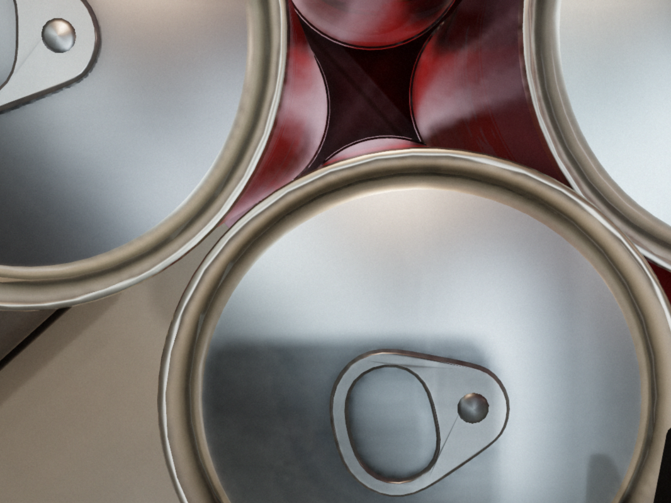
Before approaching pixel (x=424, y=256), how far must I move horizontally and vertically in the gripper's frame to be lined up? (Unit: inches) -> 0.8 in right, then 0.5 in up
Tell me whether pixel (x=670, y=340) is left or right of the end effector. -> right
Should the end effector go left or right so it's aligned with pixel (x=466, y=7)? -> right
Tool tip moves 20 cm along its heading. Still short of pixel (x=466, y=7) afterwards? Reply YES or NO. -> NO
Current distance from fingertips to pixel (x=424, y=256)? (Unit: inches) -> 1.7 in
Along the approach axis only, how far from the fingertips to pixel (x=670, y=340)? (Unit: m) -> 0.030 m
